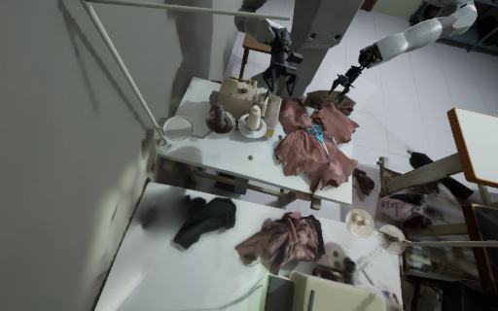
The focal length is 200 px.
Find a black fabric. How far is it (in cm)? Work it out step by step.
Pixel: (222, 214)
Opposite edges: (175, 236), (236, 207)
Apparent size = √((236 − 175)² + (236 − 207)²) = 68 px
Actual size ≈ 26.7 cm
Depth = focal length × actual size ÷ apparent size = 200 × 26.7 ÷ 68 = 78.5 cm
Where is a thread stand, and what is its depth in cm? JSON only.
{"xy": [185, 127], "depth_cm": 79.2}
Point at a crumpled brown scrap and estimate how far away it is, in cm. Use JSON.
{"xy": [361, 178], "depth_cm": 178.9}
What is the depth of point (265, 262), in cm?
78.9
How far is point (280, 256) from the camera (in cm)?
76.8
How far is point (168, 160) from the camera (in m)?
0.968
